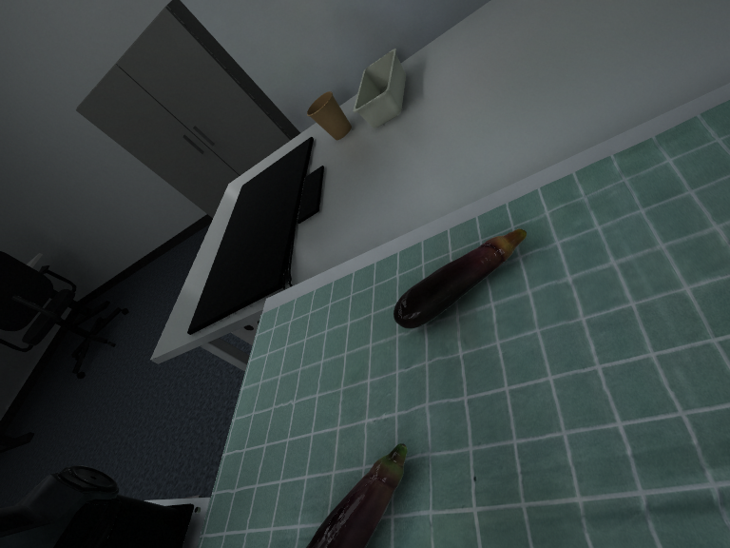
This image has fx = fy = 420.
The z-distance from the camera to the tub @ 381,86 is 103.4 centimetres.
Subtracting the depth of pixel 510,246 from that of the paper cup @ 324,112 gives 52.6 centimetres.
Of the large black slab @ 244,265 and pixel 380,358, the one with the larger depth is the large black slab @ 244,265.
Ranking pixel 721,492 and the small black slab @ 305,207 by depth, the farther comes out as the small black slab @ 305,207.
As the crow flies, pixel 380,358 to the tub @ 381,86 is 77.8 centimetres.
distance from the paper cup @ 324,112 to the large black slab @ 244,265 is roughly 39.3 centimetres
